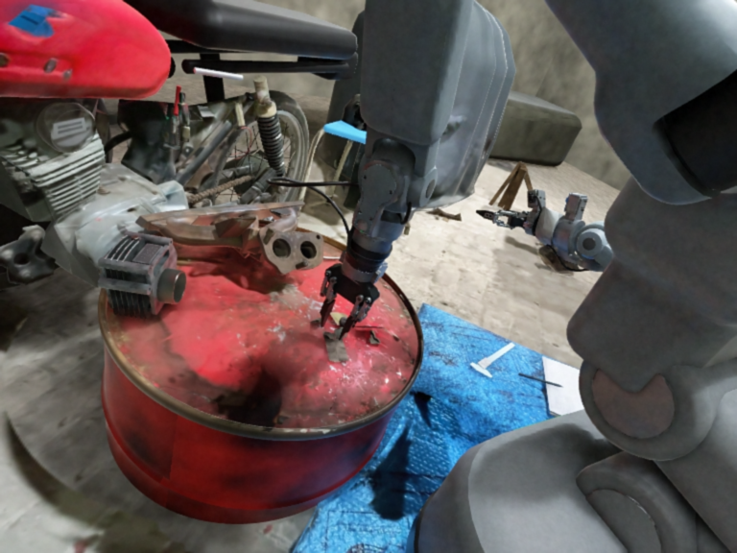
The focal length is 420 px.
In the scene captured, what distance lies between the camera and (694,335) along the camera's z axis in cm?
46.2

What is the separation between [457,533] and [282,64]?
102.1 centimetres

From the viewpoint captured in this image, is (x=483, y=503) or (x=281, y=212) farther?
(x=281, y=212)

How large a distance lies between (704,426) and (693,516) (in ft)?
0.404

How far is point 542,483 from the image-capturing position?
0.580 meters

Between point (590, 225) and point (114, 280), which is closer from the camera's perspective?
point (114, 280)

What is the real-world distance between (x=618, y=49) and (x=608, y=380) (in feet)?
1.304

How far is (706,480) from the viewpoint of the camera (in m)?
0.468

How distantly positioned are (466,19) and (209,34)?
1.768ft

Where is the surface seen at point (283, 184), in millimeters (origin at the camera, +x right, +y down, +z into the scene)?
(-116, -125, 576)

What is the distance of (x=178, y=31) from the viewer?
76.0cm

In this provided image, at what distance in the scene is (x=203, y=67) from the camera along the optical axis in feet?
2.692

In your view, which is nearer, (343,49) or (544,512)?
(544,512)

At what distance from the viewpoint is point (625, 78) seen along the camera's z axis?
0.329 metres

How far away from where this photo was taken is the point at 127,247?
61.6 cm

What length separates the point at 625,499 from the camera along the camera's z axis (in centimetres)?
52.9

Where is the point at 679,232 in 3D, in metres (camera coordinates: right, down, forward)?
(0.316, -0.044, 0.428)
